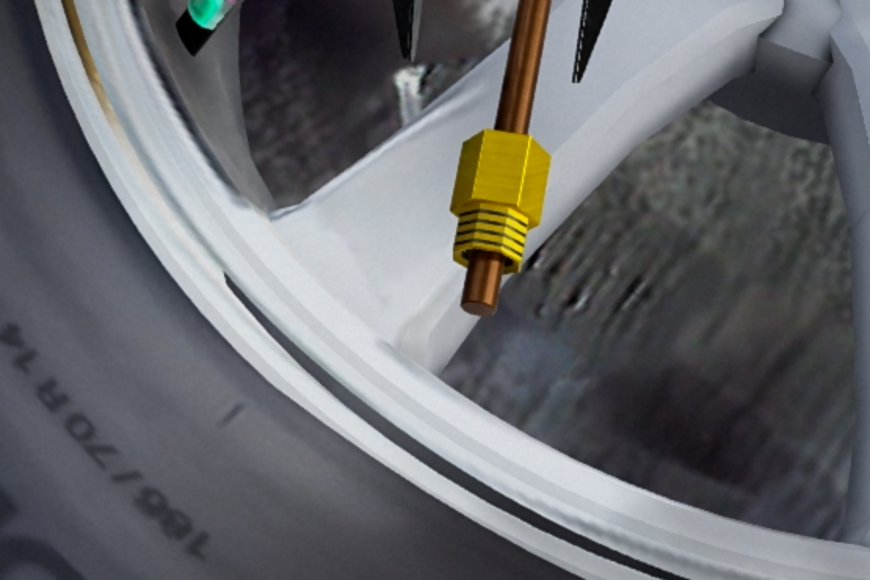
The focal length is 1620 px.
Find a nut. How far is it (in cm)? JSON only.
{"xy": [493, 160], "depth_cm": 30.5}
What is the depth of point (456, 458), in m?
0.297
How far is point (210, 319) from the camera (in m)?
0.302
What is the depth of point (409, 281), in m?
0.315
